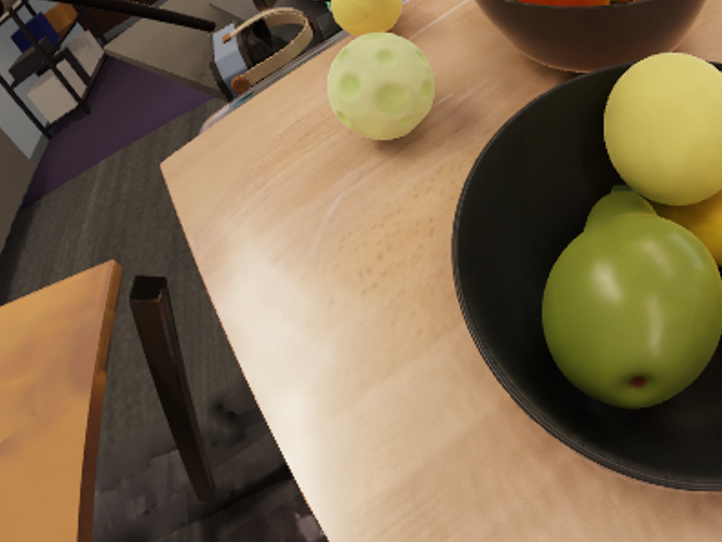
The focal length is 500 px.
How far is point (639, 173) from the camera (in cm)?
16.1
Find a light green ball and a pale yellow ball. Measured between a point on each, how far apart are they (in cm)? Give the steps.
Light green ball: pixel (386, 70), depth: about 26.4 cm
Pale yellow ball: pixel (682, 120), depth: about 14.1 cm
Offset across the image: about 10.3 cm
Depth offset = 26.4 - 14.1 = 12.3 cm
Distance = sqrt(offset across the image^2 + depth offset^2) = sqrt(10.3^2 + 12.3^2) = 16.0 cm
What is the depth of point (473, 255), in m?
0.172
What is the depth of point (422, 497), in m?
0.170
